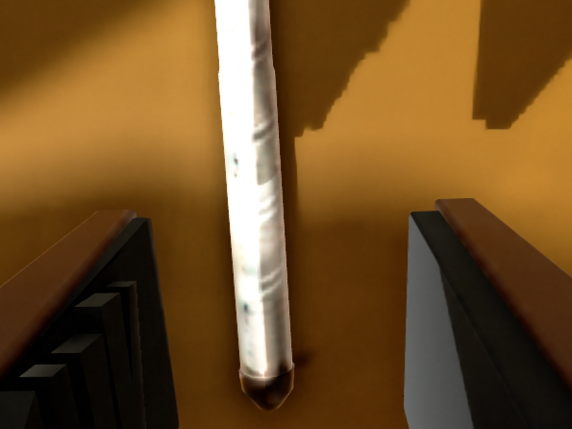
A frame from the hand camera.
Q: Of pixel (57, 269) and the white pen @ (244, 187), which lies nearer to the camera?
A: pixel (57, 269)
Q: Camera-to-pixel (249, 145) range?
A: 3.8 inches
Q: Distance to pixel (267, 351) exceeds distance to pixel (153, 252) by how much?
A: 1.6 inches
Q: Which is closer to where the photo was taken from, pixel (240, 375) or pixel (466, 422)?
A: pixel (466, 422)
